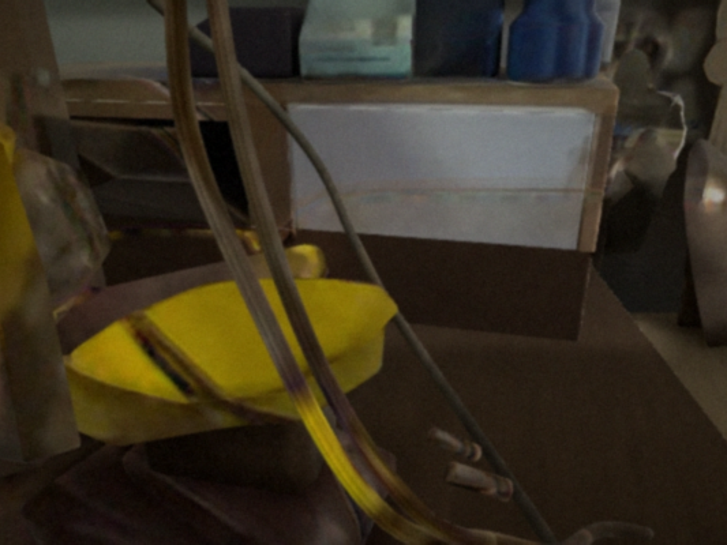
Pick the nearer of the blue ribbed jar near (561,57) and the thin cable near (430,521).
The thin cable
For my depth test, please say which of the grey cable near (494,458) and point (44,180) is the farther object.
Point (44,180)
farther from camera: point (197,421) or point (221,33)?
Point (197,421)
